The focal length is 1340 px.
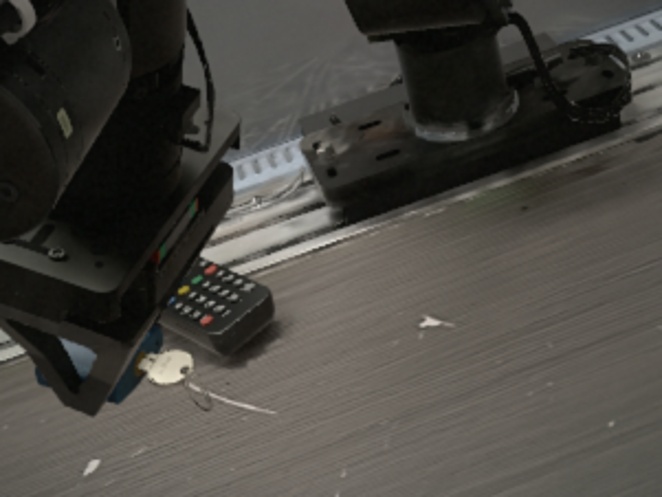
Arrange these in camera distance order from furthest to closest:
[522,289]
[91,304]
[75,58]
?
[522,289]
[91,304]
[75,58]

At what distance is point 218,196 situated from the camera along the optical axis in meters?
0.471

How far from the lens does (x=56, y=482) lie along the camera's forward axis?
2.238 feet

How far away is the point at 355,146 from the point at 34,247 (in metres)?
0.421

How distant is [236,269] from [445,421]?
199 mm

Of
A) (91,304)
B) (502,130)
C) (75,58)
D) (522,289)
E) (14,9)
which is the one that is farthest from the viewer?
(502,130)

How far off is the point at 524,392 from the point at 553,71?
0.263 m

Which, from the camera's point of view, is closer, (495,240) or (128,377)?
(128,377)

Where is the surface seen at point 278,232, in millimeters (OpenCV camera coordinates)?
(-32, -10, 818)

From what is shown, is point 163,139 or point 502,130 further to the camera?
point 502,130

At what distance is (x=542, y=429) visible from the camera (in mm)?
627

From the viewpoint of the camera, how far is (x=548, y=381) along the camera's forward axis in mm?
652

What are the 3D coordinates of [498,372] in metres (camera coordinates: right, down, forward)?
(0.083, 0.062, 0.667)

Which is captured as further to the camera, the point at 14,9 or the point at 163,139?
the point at 163,139

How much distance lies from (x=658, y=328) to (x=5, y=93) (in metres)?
0.437

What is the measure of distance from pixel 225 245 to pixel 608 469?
0.310 metres

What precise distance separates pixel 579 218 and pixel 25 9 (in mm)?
504

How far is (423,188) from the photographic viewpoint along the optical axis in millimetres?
811

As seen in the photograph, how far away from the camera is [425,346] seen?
2.289 ft

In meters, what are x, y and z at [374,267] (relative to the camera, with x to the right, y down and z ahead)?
(0.025, 0.011, 0.768)

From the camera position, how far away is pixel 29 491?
68.2 cm

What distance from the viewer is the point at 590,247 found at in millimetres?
732

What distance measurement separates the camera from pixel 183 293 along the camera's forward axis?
2.462 ft
